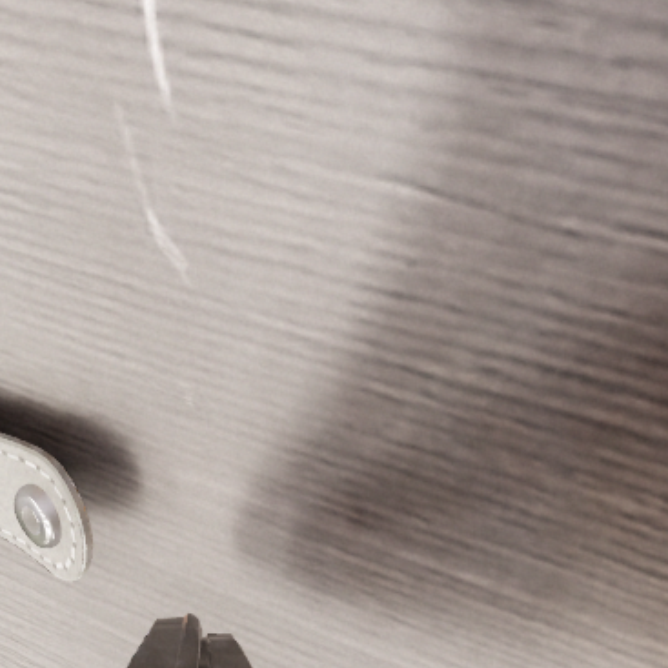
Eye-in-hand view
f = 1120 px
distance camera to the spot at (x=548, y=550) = 13 centimeters.
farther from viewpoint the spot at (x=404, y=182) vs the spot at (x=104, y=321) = The spot at (x=104, y=321).
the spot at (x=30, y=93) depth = 12 centimeters.
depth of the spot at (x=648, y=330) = 11 centimeters.
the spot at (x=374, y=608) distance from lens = 15 centimeters.
